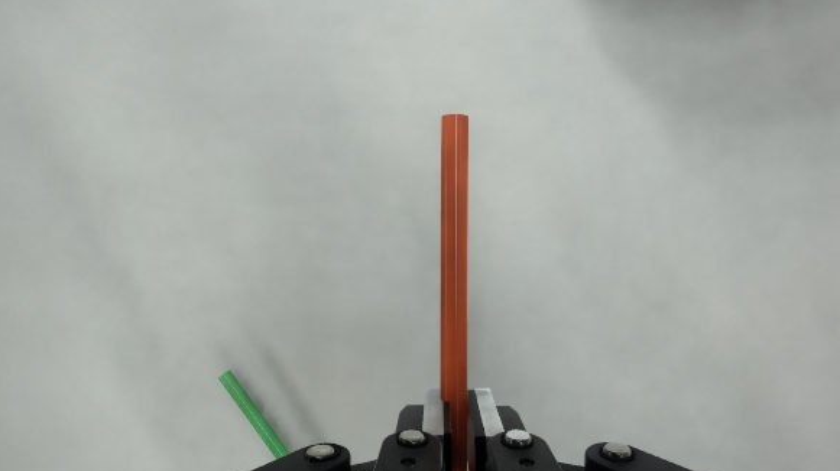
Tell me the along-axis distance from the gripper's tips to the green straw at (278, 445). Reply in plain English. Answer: The green straw at (278, 445) lies ahead of the gripper tips, along the gripper axis, by 12.8 centimeters.
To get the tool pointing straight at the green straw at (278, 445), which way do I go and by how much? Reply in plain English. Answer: To center the green straw at (278, 445) on the tool axis, the gripper moves 9.2 centimeters left and 6.1 centimeters down.
